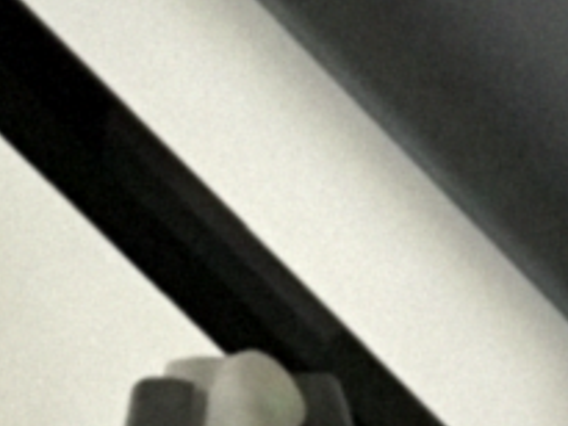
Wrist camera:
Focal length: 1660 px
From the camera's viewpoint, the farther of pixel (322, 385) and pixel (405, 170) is pixel (405, 170).
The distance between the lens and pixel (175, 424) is 0.150 metres.
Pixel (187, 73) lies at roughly 0.287 metres from the camera.
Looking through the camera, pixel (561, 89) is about 0.288 metres away.
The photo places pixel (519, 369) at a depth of 0.315 metres.
